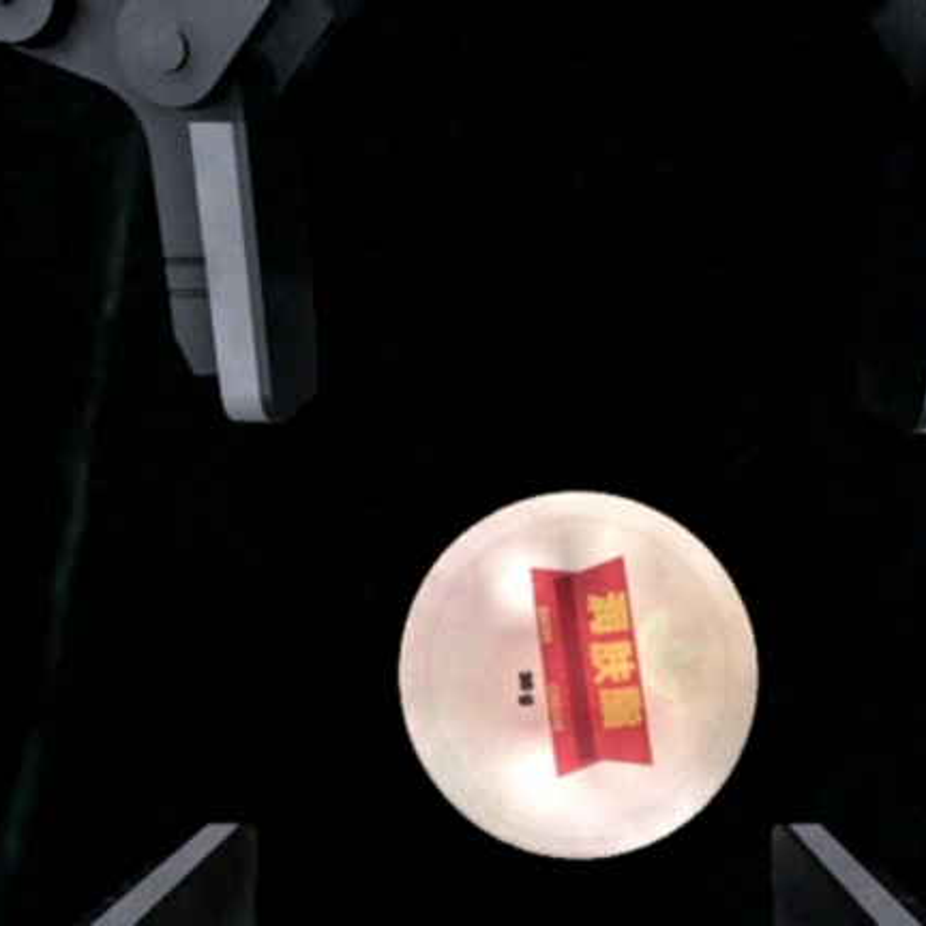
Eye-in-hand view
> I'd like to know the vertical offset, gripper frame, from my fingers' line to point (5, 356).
10.2 centimetres up.
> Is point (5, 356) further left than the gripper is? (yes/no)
Yes.
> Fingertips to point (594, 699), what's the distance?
4.4 centimetres.
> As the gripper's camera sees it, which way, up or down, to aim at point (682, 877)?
Down.
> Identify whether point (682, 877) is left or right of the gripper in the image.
Right.
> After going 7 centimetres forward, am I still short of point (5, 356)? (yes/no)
No.
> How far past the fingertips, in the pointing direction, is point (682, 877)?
4.8 centimetres.
